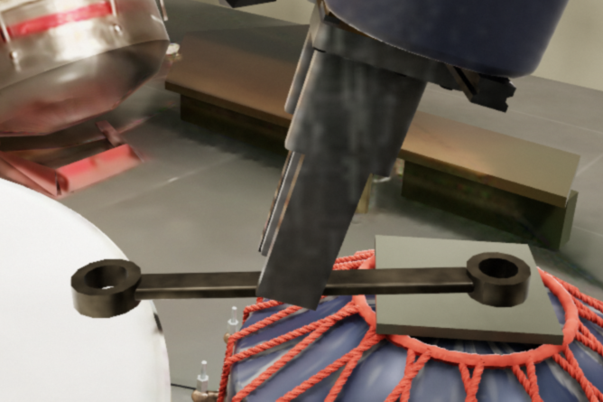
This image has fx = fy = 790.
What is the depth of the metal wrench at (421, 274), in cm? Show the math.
Actual size ≈ 6.0 cm
Opposite edges: (334, 269), (529, 281)
Apparent size = √((529 − 334)² + (281 − 269)²) = 195 px
Depth = focal length × actual size ÷ apparent size = 790 × 6.0 ÷ 195 = 24.3 cm
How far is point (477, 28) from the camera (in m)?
0.139
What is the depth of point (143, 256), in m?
1.357
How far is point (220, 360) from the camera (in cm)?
109.5
